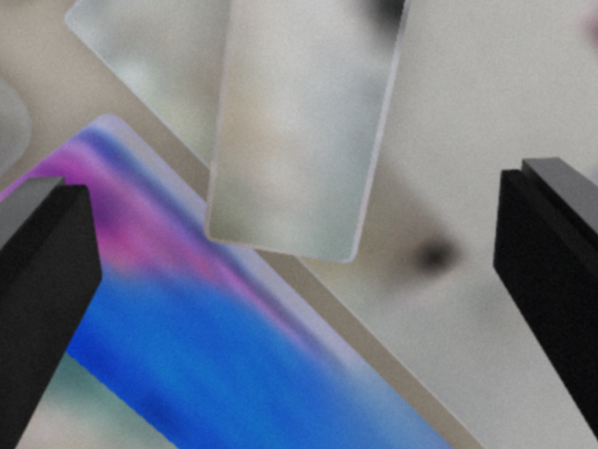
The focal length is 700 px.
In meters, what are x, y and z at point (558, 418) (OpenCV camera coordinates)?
(0.071, 0.053, 0.194)

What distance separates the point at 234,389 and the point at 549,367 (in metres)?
0.099

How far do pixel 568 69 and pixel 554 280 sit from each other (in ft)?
0.361

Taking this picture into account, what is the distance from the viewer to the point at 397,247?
17.7cm

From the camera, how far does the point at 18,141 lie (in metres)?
0.165

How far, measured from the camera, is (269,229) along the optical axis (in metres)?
0.160

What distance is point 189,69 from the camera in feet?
0.529

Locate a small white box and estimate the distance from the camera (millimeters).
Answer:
(270, 135), 151 millimeters

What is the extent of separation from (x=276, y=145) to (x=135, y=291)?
47mm

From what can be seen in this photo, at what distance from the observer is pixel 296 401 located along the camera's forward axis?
14.5 cm

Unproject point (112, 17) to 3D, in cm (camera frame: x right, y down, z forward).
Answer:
(-4.2, -4.7, 15.7)

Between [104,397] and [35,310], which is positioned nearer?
[35,310]

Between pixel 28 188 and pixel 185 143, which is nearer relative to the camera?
pixel 28 188

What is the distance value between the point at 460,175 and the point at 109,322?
3.71 inches

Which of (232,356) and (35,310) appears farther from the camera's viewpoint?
(232,356)

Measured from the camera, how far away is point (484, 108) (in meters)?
0.163

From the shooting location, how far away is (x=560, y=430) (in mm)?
196

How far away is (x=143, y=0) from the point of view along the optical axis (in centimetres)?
15.6
